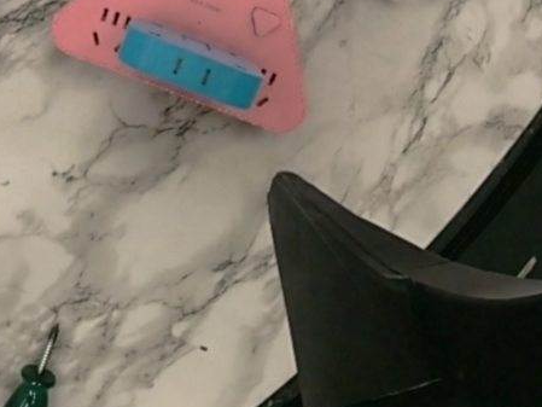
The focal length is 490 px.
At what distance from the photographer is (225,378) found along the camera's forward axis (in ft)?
1.11

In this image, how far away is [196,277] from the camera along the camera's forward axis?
318 mm

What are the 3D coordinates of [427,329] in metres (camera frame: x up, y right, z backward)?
(-0.019, 0.025, -0.074)

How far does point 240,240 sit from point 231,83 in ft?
0.45

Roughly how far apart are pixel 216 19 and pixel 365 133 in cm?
13.1

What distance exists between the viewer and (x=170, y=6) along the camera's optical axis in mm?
237

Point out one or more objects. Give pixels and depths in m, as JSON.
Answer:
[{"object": "blue plug", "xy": [242, 74], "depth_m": 0.203}]

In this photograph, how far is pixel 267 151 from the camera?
0.31 metres

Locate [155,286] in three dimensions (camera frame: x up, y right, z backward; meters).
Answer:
(-0.055, -0.074, -0.313)

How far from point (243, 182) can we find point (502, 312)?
0.26m

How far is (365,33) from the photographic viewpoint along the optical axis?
0.31 metres

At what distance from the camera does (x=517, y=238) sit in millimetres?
374

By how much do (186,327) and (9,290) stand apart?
122 millimetres

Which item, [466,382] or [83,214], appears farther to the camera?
[83,214]

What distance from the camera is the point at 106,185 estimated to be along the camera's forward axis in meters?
0.29

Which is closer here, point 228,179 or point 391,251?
point 391,251

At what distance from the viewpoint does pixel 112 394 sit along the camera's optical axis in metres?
0.32

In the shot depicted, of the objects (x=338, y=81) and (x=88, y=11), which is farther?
(x=338, y=81)
